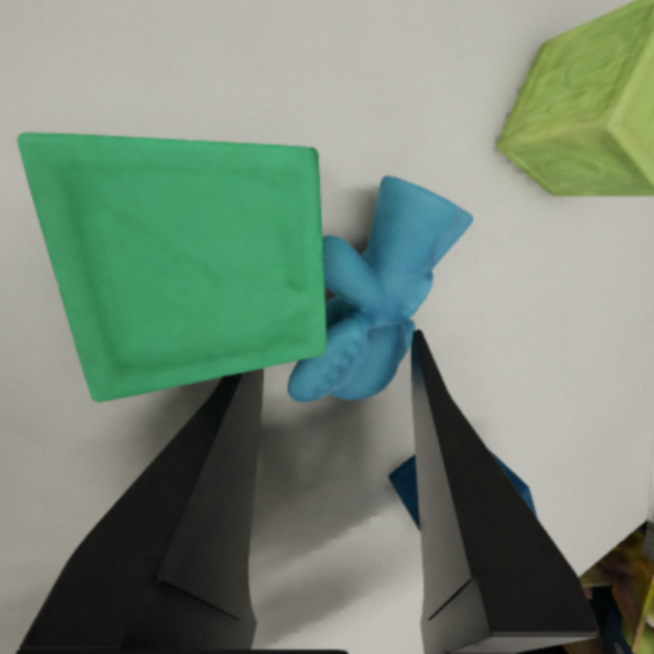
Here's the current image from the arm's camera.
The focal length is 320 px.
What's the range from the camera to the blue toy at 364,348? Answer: approximately 11.4 centimeters
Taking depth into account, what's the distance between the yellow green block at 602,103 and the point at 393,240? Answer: approximately 9.8 centimeters
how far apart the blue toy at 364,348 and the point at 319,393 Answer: approximately 2.1 centimeters
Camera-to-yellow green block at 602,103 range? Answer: approximately 9.8 centimeters
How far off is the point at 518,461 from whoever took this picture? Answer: approximately 24.2 centimeters
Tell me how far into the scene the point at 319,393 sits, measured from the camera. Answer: approximately 10.9 centimeters
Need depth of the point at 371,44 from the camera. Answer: approximately 11.1 centimeters
